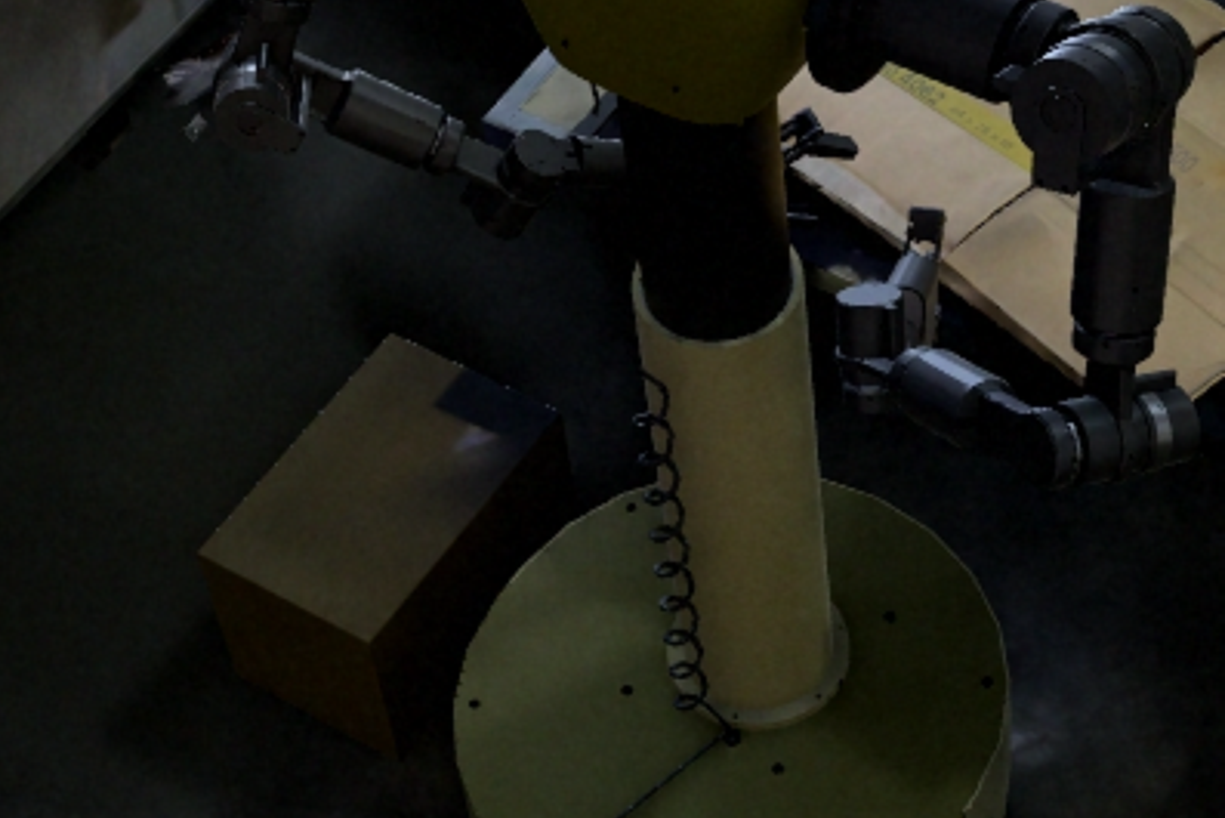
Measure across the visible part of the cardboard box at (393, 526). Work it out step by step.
Physical span ≈ 44.9 cm
Endpoints: (277, 694), (493, 383)
Span in pixels = sqrt((493 - 277)^2 + (694 - 383)^2) = 379 px
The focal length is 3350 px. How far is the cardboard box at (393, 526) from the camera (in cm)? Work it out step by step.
Distance from the camera = focal length * physical span / span in pixels = 3350 * 44.9 / 379 = 396.9 cm
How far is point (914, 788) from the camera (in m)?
3.388
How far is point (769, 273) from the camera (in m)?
2.972
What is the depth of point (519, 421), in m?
3.897
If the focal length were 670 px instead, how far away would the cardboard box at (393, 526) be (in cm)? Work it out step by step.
Distance from the camera = focal length * physical span / span in pixels = 670 * 44.9 / 379 = 79.4 cm
